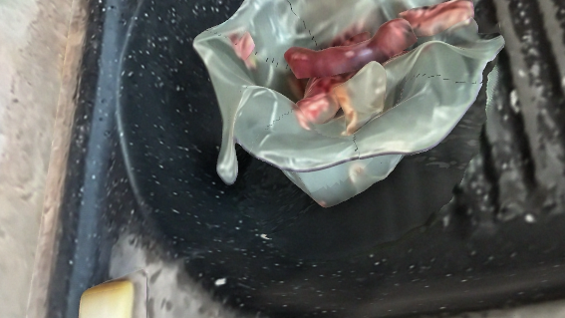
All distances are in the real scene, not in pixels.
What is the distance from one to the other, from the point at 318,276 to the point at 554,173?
165mm

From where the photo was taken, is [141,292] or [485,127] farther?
[141,292]

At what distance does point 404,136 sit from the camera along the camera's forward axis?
29.6cm

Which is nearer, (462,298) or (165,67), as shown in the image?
(462,298)

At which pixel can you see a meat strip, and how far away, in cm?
(454, 13), 34.1 cm

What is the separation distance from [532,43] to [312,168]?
157mm

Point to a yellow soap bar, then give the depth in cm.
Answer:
(121,305), 34.3 cm

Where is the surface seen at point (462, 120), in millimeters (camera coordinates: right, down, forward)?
(122, -26, 331)

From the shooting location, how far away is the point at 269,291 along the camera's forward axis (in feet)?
1.063

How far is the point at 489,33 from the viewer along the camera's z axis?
32.4cm

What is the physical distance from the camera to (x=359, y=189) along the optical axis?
0.377 metres

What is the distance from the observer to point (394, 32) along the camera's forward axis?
1.139 feet

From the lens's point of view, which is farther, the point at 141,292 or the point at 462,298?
the point at 141,292

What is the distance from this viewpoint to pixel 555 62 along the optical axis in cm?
29.1

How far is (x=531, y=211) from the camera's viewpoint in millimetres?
288

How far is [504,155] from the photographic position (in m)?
0.304

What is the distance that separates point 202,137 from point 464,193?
9.98 inches

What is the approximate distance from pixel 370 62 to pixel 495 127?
9.4 centimetres

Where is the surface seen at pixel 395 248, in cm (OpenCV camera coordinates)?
(8.2, 6.5, 35.4)
